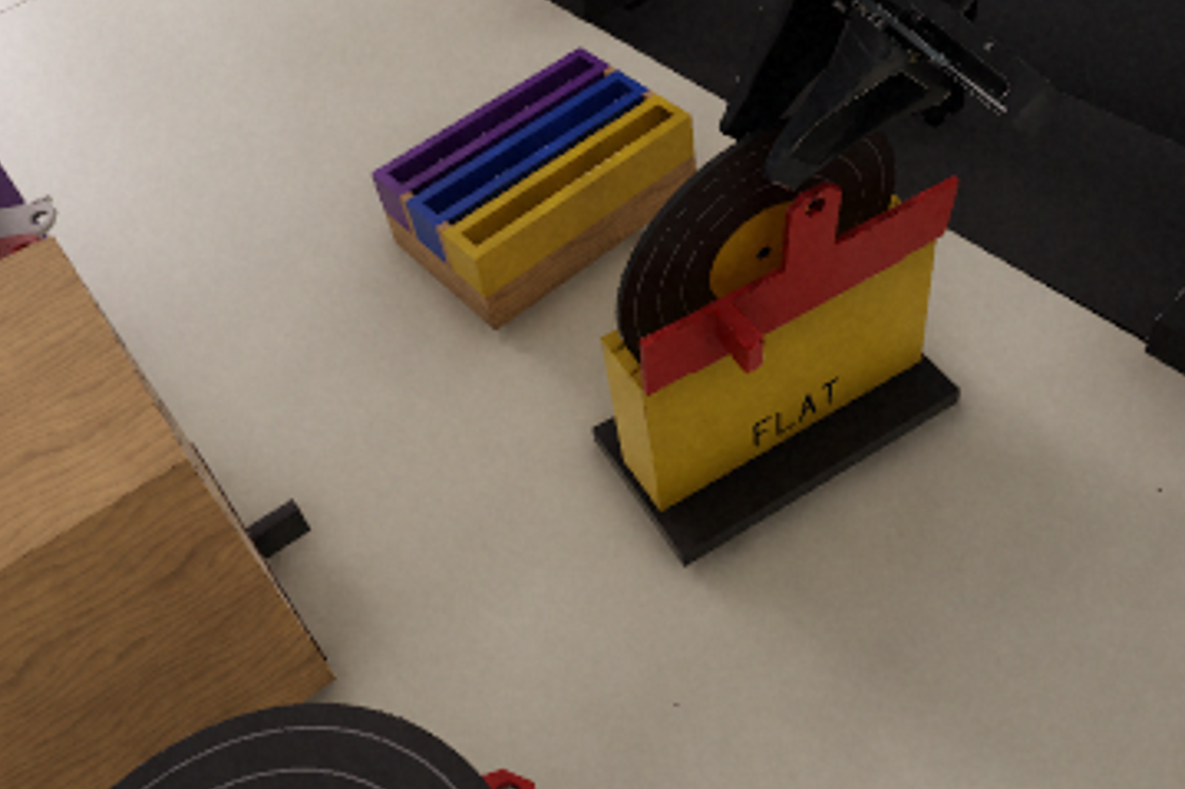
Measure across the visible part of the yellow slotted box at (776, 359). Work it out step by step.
True size ≈ 19.5 cm
Edge pixels: (609, 461), (933, 265)
Size in pixels = √((933 − 609)² + (461 − 265)²) = 379 px
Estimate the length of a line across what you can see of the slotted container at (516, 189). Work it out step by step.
True size ≈ 18.3 cm
Edge pixels: (416, 263), (656, 95)
Size in pixels = √((656 − 416)² + (263 − 95)²) = 293 px
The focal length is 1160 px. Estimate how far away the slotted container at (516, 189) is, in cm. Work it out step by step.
Distance = focal length × true size / size in pixels = 1160 × 18.3 / 293 = 72.5 cm
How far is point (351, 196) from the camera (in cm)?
78.5
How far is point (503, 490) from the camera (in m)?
0.614
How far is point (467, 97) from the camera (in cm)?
84.9
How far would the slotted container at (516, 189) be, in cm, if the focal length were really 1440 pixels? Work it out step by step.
Distance = focal length × true size / size in pixels = 1440 × 18.3 / 293 = 89.9 cm
